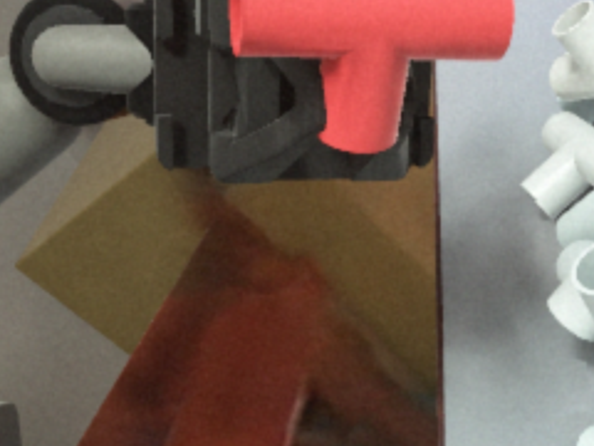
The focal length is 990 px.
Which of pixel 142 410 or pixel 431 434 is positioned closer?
pixel 142 410

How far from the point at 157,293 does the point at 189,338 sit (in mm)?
251

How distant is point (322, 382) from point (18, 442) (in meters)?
1.045

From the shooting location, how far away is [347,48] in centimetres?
25.6

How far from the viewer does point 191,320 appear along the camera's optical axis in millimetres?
1103

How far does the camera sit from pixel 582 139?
477 mm

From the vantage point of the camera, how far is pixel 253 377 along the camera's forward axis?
1.096m

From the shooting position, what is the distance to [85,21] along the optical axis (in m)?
0.458

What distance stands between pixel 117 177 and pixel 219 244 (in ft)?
0.504

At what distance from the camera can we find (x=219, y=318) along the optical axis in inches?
44.38

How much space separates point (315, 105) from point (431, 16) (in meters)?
0.040

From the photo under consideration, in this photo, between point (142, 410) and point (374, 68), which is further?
point (142, 410)

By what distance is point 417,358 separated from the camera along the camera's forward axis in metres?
1.319

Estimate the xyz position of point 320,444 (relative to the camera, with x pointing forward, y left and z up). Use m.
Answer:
(1.099, -0.027, -0.243)

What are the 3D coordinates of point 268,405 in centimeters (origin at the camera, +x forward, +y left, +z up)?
(108.1, 3.0, -19.5)

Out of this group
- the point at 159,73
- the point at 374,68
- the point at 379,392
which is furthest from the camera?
the point at 379,392

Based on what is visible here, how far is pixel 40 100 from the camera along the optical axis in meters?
0.475

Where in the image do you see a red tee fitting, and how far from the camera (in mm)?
(332, 13), 250 mm
